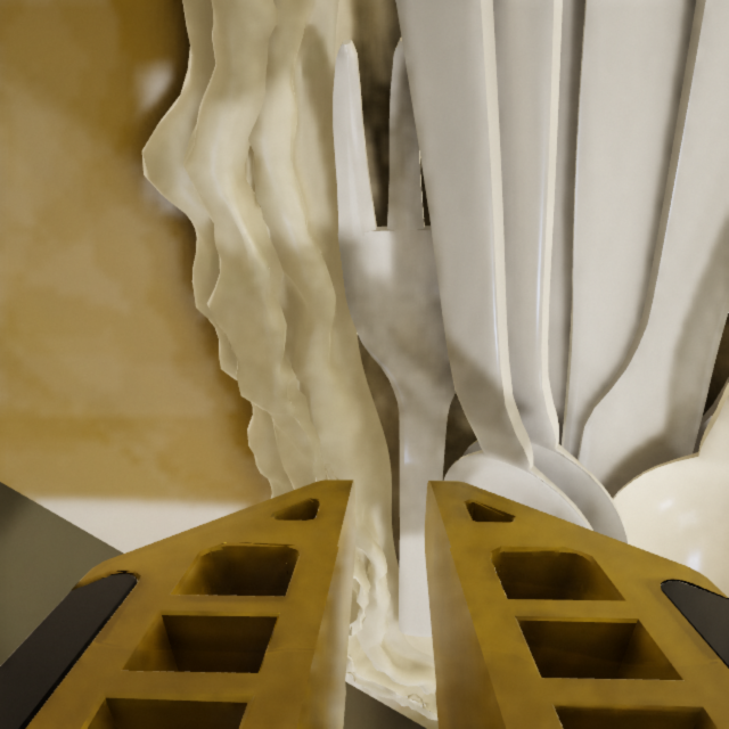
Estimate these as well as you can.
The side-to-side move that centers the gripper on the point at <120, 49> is 3 centimetres to the left.
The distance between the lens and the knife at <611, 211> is 8 centimetres.
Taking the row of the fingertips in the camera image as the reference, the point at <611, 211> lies above it.
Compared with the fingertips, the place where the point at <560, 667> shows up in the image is lower.
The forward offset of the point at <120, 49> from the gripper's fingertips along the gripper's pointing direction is 2 centimetres.
